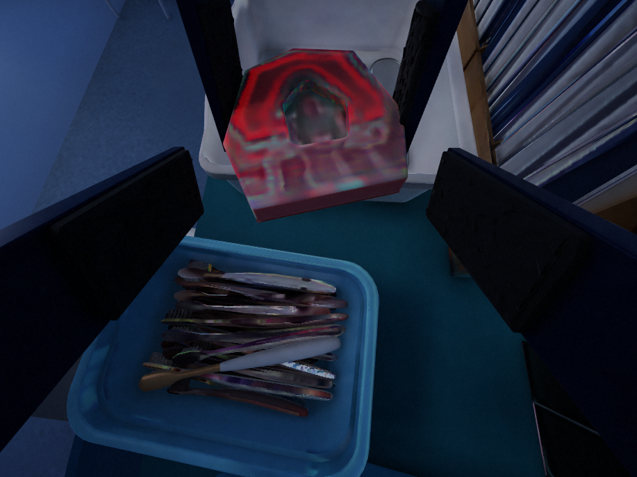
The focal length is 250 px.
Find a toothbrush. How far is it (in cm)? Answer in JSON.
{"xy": [318, 300], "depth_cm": 24.9}
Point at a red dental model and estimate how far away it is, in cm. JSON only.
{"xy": [287, 139], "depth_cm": 9.4}
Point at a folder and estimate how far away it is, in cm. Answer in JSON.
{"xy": [538, 34], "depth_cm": 22.2}
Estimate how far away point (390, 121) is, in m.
0.098
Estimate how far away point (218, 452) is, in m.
0.177
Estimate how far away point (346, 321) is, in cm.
24.7
